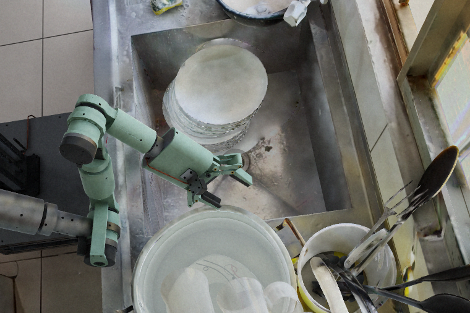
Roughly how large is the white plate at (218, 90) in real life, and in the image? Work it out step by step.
Real size ~ 26.9 cm
Edges: (175, 84), (267, 84)
Apparent size = 267 - 175 = 92 px
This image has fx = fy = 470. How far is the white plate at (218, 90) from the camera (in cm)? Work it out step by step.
Depth = focal length * real size / apparent size = 470 * 26.9 / 92 = 137.4 cm
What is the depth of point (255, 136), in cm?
155.2
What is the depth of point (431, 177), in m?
0.833
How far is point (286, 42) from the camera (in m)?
1.461
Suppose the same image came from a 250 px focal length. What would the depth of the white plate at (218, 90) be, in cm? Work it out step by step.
Depth = focal length * real size / apparent size = 250 * 26.9 / 92 = 73.1 cm
